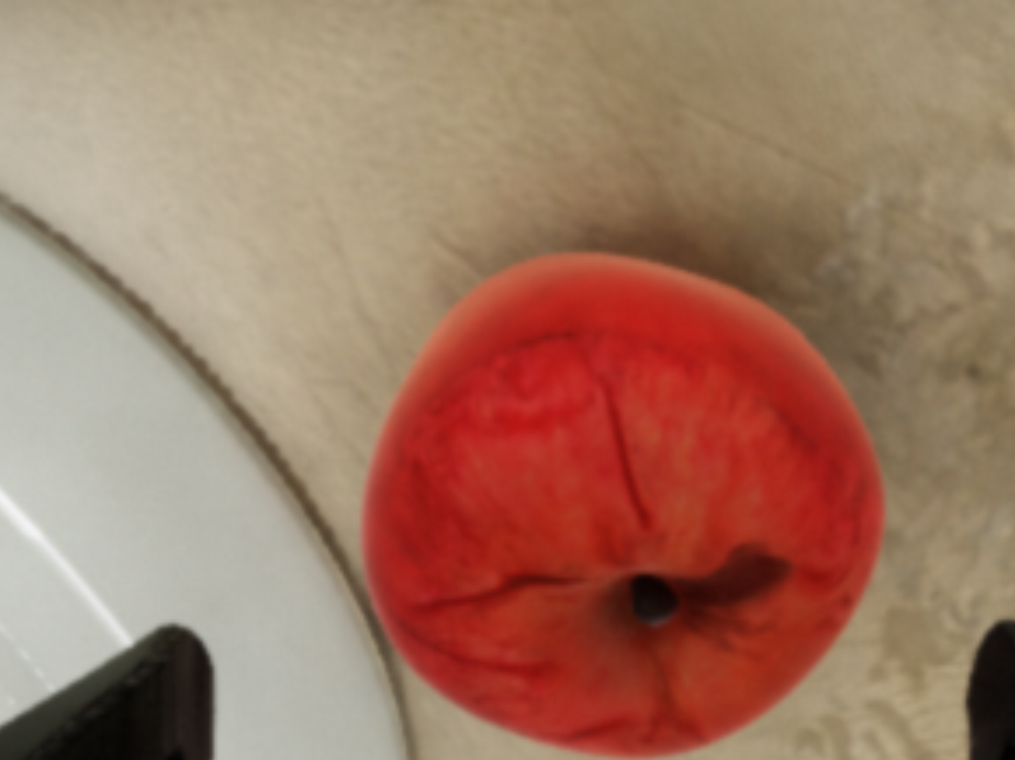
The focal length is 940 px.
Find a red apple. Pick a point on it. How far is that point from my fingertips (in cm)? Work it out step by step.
Where the fingertips would meet: pixel (599, 691), depth ~ 9.6 cm
Red apple: pixel (624, 541), depth ~ 8.6 cm
Forward = object depth - fingertip depth = 8.6 - 9.6 = -1.0 cm
Right of the fingertips ~ 0.2 cm
Down from the fingertips ~ -1.7 cm
Straight-line distance = sqrt(forward**2 + right**2 + down**2) = sqrt((-1.0)**2 + 0.2**2 + (-1.7)**2) = 2.0 cm
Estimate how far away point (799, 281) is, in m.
0.14
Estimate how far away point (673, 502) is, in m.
0.09
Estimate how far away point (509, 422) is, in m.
0.08
